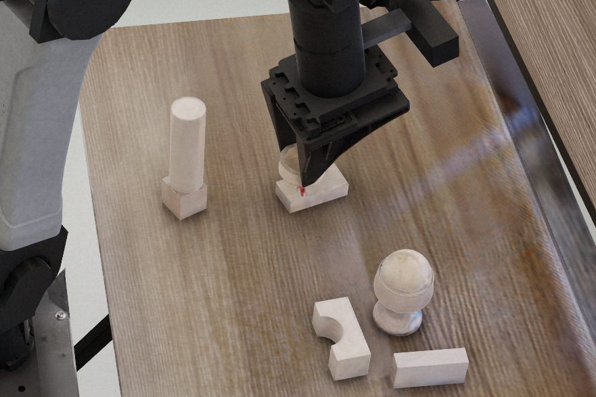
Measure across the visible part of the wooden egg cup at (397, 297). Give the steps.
Physical span ≈ 4.4 cm
Edge pixels: (374, 292), (426, 304)
Apparent span = √((426 − 374)² + (304 − 292)²) = 53 px
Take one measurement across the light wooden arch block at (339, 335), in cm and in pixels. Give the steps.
Physical span ≈ 6.8 cm
Edge pixels: (326, 300), (355, 376)
Apparent span = √((355 − 326)² + (376 − 300)²) = 81 px
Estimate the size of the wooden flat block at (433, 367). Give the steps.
Physical span ≈ 6.3 cm
Edge pixels: (390, 371), (468, 364)
Apparent span = √((468 − 390)² + (371 − 364)²) = 78 px
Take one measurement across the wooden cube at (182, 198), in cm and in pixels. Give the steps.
Physical span ≈ 4.2 cm
Edge pixels: (161, 198), (207, 198)
Apparent span = 207 − 161 = 46 px
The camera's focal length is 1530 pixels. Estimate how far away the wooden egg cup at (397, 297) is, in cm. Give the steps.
Depth = focal length × physical span ÷ apparent span = 1530 × 4.4 ÷ 53 = 127.0 cm
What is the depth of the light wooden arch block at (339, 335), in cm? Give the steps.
Depth = focal length × physical span ÷ apparent span = 1530 × 6.8 ÷ 81 = 128.4 cm
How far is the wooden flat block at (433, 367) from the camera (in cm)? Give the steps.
Depth = focal length × physical span ÷ apparent span = 1530 × 6.3 ÷ 78 = 123.6 cm
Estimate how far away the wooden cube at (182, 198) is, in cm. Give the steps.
Depth = focal length × physical span ÷ apparent span = 1530 × 4.2 ÷ 46 = 139.7 cm
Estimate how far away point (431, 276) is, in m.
1.264
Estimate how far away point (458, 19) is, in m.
1.581
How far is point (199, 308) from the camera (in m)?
1.316
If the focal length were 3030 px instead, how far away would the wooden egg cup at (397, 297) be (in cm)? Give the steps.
Depth = focal length × physical span ÷ apparent span = 3030 × 4.4 ÷ 53 = 251.5 cm
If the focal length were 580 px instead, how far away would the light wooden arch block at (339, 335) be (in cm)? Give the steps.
Depth = focal length × physical span ÷ apparent span = 580 × 6.8 ÷ 81 = 48.7 cm
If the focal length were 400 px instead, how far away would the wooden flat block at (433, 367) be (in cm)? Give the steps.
Depth = focal length × physical span ÷ apparent span = 400 × 6.3 ÷ 78 = 32.3 cm
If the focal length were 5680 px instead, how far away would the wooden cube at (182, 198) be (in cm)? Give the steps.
Depth = focal length × physical span ÷ apparent span = 5680 × 4.2 ÷ 46 = 518.6 cm
